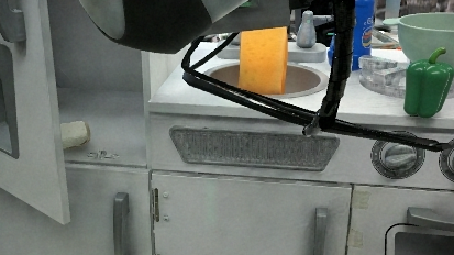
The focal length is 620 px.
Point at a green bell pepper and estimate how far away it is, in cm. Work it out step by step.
Position in the image: (423, 87)
Endpoints: (427, 118), (431, 55)
Span in the image = √((431 − 427)² + (118 − 55)²) = 63 px
Real span ≈ 6.6 cm
Distance = focal length × real span / span in the image = 620 × 6.6 / 63 = 65.0 cm
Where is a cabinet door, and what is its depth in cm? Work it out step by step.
Position in the image: (222, 253)
Endpoints: (154, 231), (345, 249)
Span in the image = √((345 − 154)² + (249 − 231)²) = 192 px
Real span ≈ 23.7 cm
Distance = focal length × real span / span in the image = 620 × 23.7 / 192 = 76.5 cm
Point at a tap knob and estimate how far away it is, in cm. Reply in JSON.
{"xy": [301, 41], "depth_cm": 87.6}
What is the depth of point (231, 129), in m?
0.71
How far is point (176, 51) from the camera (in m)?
0.35
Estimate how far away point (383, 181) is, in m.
0.71
